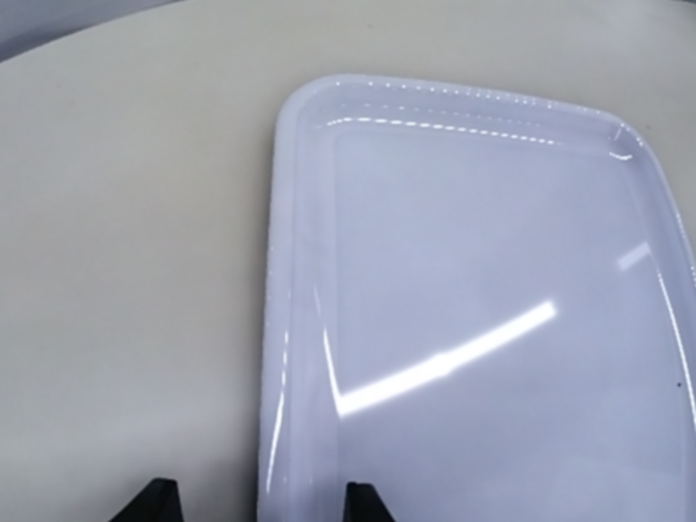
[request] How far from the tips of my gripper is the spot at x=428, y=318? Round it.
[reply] 0.08 m.
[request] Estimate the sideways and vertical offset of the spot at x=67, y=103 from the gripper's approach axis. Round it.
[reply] 0.10 m to the left; 0.12 m up.
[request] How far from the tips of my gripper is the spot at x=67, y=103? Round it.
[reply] 0.18 m.
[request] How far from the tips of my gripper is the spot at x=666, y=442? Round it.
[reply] 0.16 m.
